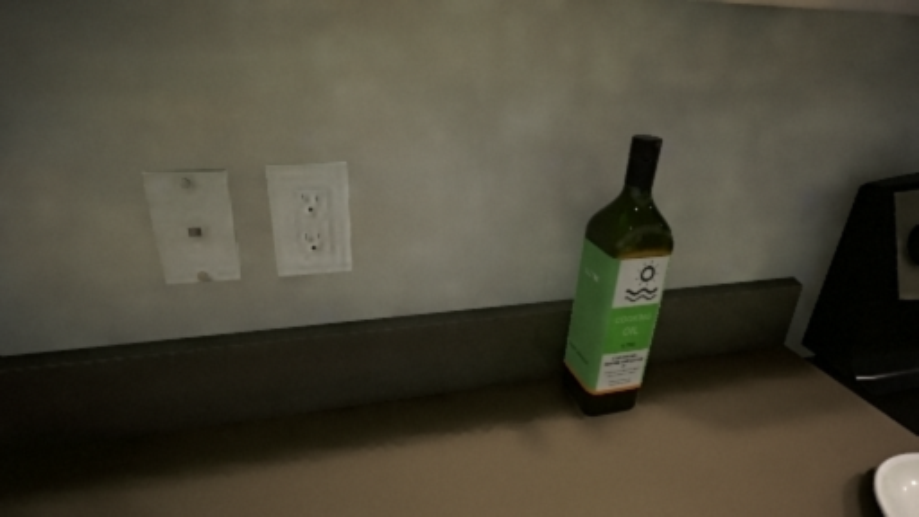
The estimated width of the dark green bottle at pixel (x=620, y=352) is 9.3 cm.
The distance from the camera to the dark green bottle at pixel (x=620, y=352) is 57.2 cm.
